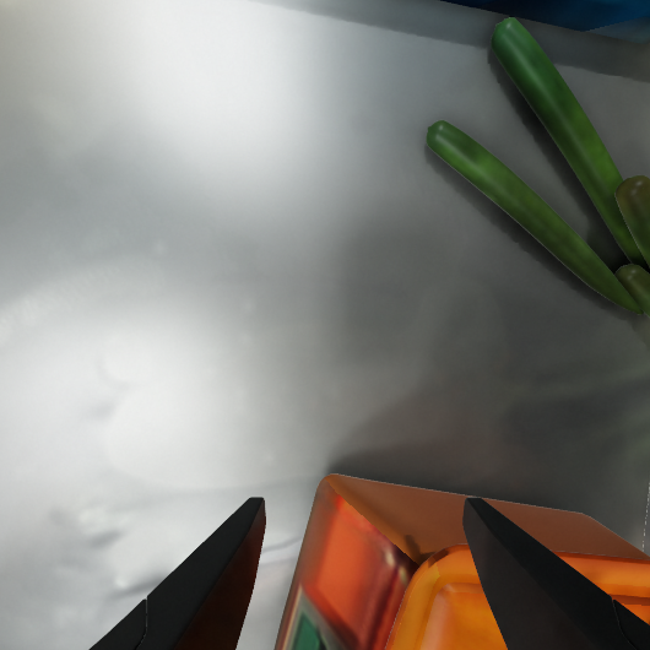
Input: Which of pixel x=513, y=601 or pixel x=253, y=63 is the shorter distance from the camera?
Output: pixel x=513, y=601
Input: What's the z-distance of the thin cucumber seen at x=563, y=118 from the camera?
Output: approximately 22.5 cm
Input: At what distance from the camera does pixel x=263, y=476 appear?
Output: approximately 22.7 cm
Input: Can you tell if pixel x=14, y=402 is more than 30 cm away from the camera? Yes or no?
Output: no
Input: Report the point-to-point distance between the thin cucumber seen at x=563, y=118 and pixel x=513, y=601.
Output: approximately 30.4 cm
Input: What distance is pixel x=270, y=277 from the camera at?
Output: approximately 21.8 cm
